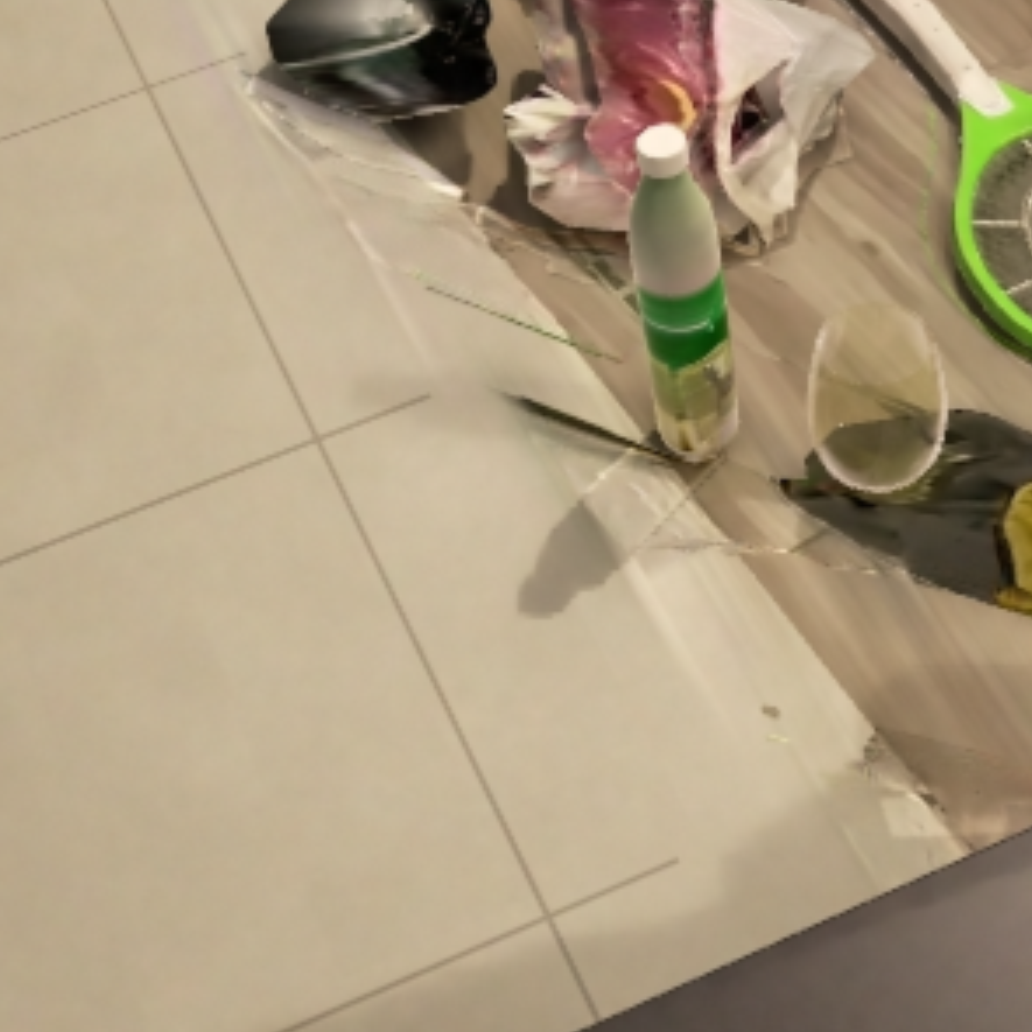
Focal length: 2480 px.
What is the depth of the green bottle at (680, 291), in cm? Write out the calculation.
Physical size ≈ 5.3 cm
Edges: (636, 298), (723, 285)
Size in the image = √((723 − 636)² + (298 − 285)²) = 88 px
Depth = focal length × physical size / size in the image = 2480 × 5.3 / 88 = 149.4 cm
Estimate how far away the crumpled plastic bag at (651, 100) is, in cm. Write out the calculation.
Physical size ≈ 19.1 cm
Edges: (542, 68), (805, 146)
Size in the image = √((805 − 542)² + (146 − 68)²) = 274 px
Depth = focal length × physical size / size in the image = 2480 × 19.1 / 274 = 172.9 cm
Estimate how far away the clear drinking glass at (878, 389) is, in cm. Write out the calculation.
Physical size ≈ 11.9 cm
Edges: (878, 300), (878, 493)
Size in the image = 493 − 300 = 193 px
Depth = focal length × physical size / size in the image = 2480 × 11.9 / 193 = 152.9 cm
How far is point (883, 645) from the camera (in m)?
1.485
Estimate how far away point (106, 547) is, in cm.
159.3
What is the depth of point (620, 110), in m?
1.666
